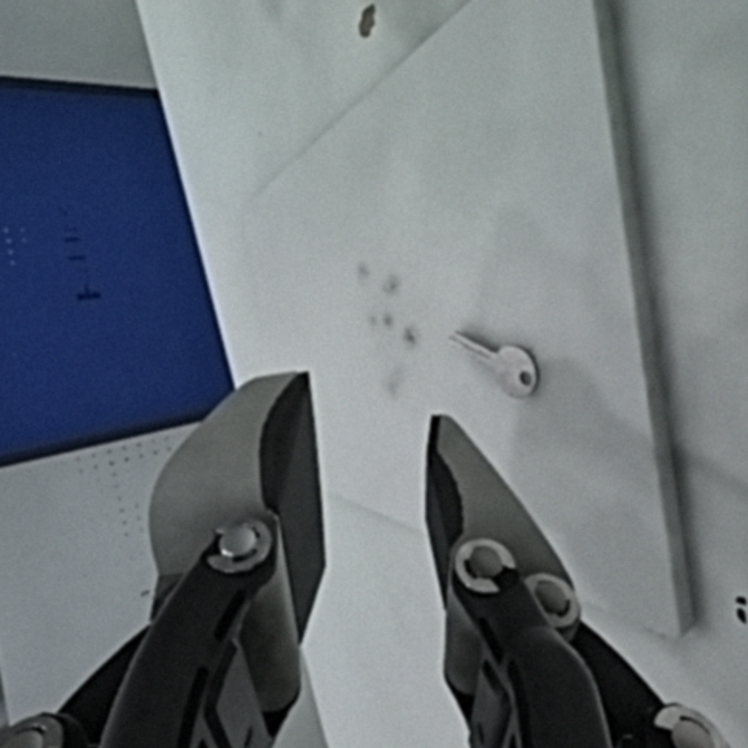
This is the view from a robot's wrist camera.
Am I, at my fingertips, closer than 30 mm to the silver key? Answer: No
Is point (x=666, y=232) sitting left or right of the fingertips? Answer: Right
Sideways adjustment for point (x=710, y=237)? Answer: Right 83 mm
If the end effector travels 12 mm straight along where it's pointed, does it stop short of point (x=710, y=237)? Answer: Yes
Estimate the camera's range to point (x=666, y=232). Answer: 142 mm
